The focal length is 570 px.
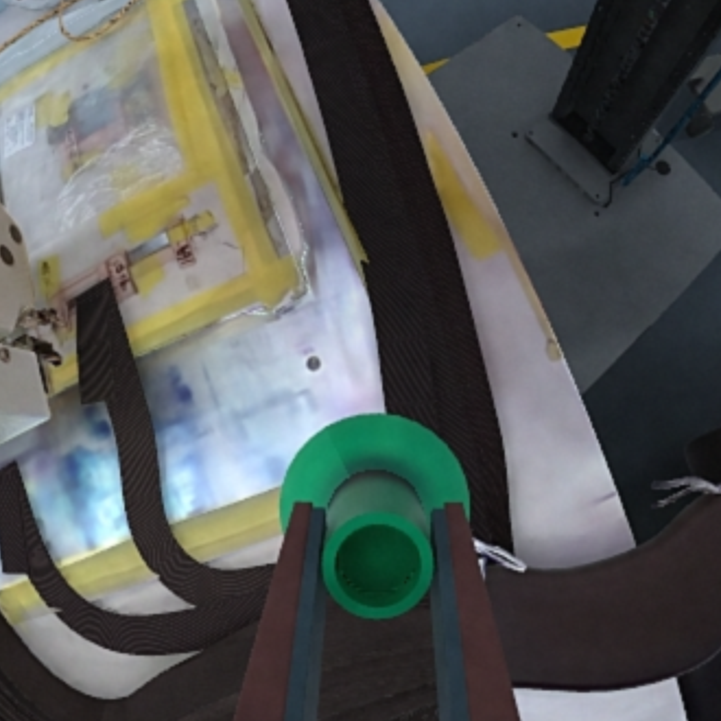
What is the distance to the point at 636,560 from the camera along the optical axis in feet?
1.14

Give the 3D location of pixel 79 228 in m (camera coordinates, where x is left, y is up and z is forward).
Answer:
(0.240, 0.116, 0.442)

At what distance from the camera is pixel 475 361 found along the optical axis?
405 mm

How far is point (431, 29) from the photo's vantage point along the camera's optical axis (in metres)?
1.34

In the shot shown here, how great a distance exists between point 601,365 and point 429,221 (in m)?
0.51

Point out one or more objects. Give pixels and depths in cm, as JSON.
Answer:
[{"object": "dark brown strap", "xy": [407, 241], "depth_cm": 42.3}, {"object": "green thread cone", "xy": [383, 553], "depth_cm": 12.5}, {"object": "dark brown straps", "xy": [140, 630], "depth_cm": 39.8}]

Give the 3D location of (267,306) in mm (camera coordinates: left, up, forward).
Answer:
(68, 40, 417)

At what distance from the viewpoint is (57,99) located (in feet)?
1.54

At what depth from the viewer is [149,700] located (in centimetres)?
36.9

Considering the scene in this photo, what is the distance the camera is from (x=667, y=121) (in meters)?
1.25

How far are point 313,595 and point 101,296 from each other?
39.0 centimetres

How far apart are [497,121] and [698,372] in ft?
2.45

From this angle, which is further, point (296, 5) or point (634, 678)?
point (296, 5)

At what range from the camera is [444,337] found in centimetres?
41.0

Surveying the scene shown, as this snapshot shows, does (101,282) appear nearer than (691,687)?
Yes

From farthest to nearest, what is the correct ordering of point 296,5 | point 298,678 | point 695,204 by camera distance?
point 695,204 → point 296,5 → point 298,678

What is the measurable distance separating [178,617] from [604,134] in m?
0.86

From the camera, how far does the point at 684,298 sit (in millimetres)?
1187
